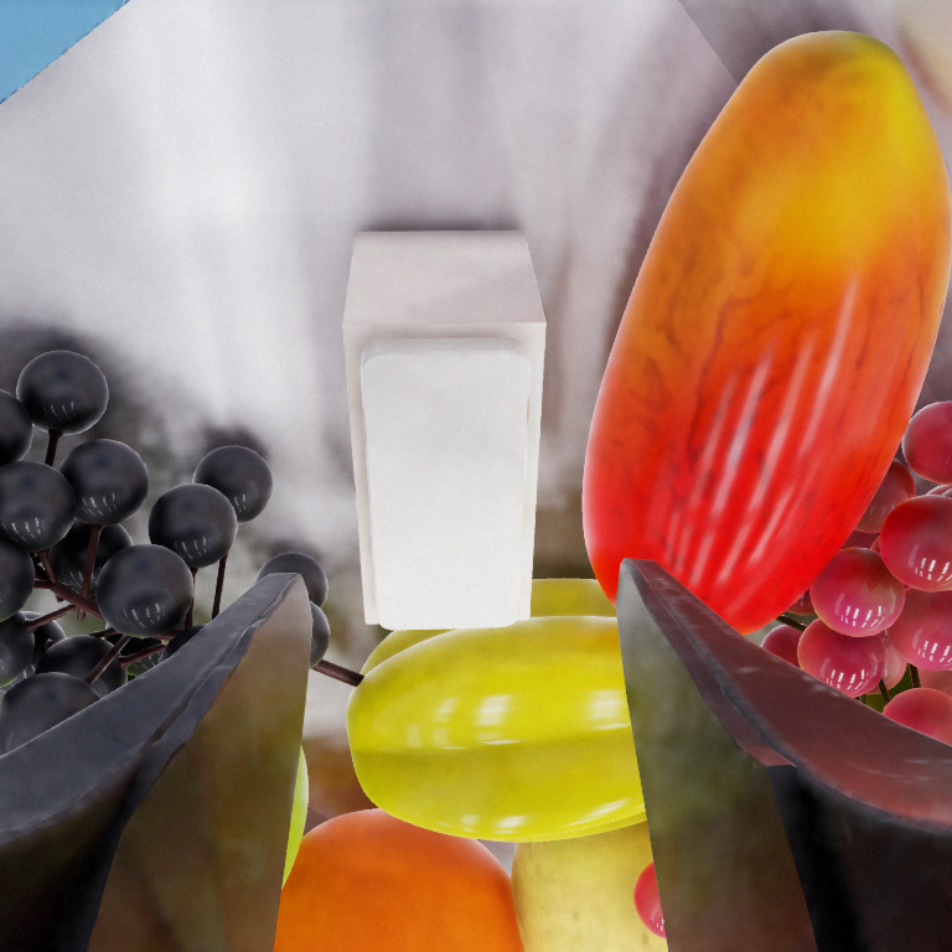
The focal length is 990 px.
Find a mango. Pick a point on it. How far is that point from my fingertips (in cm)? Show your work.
Where the fingertips would meet: at (459, 557), depth ≈ 14.1 cm
Mango: at (786, 215), depth ≈ 14.1 cm
Ahead = object depth - fingertip depth = 14.1 - 14.1 = 0.0 cm
Right of the fingertips ≈ 4.7 cm
Down from the fingertips ≈ -4.9 cm
Straight-line distance = √(ahead² + right² + down²) = √(0.0² + 4.7² + (-4.9)²) = 6.8 cm
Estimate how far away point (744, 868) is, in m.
0.082
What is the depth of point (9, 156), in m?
0.172
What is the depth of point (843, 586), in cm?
17.7
